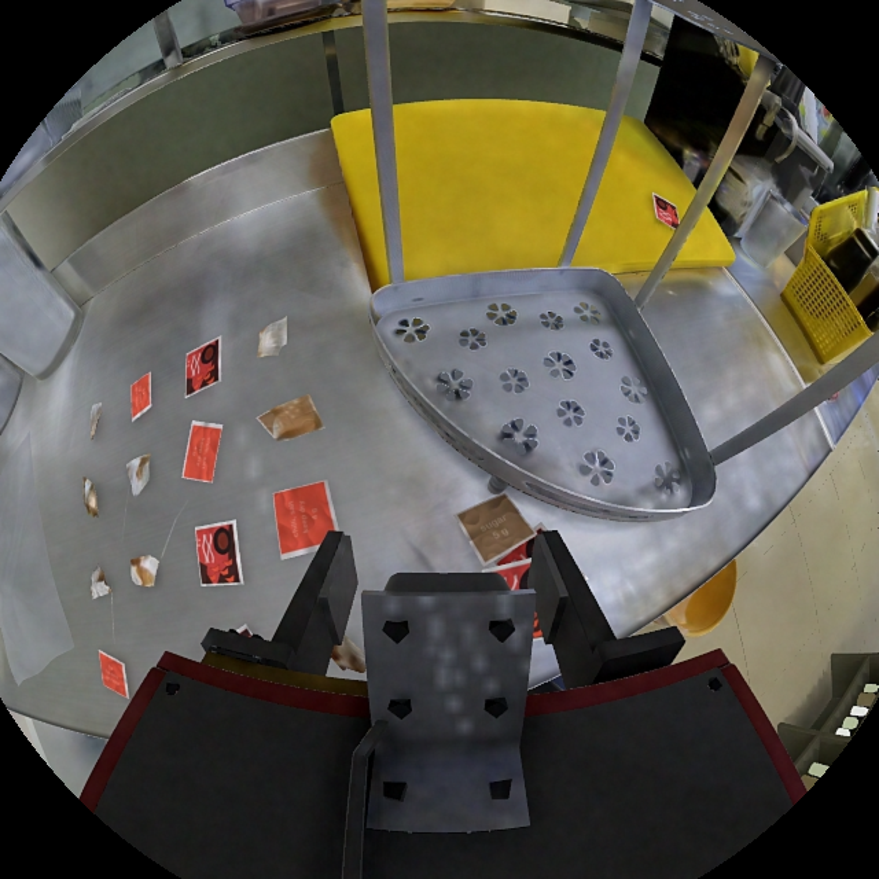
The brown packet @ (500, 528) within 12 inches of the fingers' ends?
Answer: yes
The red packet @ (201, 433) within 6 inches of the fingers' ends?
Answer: no
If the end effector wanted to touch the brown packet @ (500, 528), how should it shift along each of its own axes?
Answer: 1.7 inches right, 2.0 inches down, 3.9 inches forward
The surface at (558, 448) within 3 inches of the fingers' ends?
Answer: no
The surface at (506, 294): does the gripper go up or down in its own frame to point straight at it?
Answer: up
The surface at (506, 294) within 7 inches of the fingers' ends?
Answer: no
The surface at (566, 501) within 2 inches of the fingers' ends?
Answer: no
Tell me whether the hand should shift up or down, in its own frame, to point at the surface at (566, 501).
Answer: down
